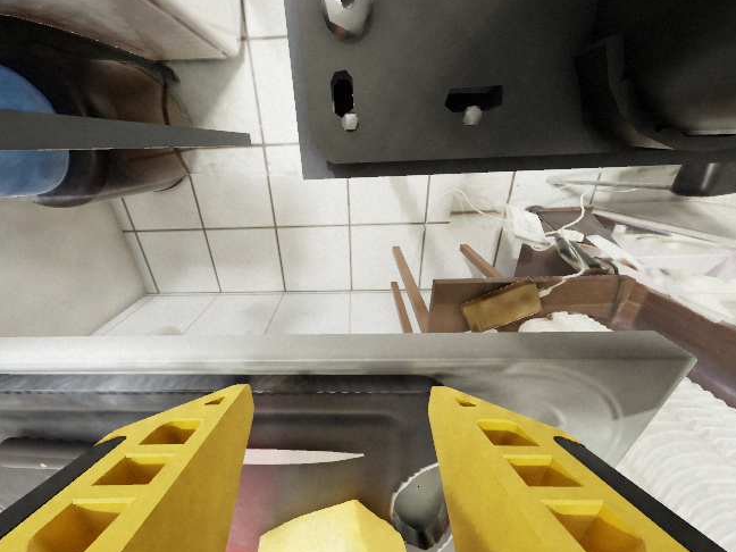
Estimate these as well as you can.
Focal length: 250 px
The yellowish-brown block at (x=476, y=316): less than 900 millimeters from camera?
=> yes
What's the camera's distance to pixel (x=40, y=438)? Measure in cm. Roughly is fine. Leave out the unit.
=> 13
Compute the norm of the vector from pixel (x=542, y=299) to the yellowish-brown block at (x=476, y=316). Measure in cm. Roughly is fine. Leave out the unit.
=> 13
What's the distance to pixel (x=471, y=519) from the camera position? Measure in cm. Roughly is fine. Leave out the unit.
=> 7
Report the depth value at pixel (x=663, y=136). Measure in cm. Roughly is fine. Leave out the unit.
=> 7
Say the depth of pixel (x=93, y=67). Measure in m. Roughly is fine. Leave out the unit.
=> 0.57
